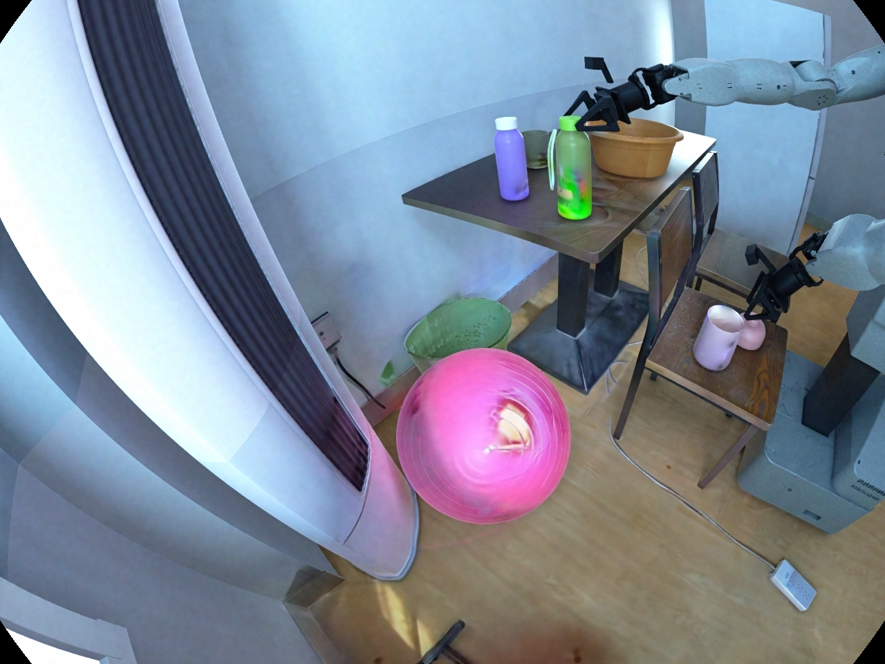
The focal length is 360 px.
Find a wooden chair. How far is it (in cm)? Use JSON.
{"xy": [762, 383], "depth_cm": 65.3}
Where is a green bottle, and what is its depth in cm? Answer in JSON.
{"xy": [567, 151], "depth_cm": 59.1}
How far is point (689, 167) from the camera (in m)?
0.848
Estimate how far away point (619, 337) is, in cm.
137.7
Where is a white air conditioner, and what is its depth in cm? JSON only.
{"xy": [145, 234], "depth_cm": 26.3}
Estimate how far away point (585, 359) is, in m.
1.312
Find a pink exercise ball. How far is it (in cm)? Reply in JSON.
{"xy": [481, 445], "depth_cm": 75.2}
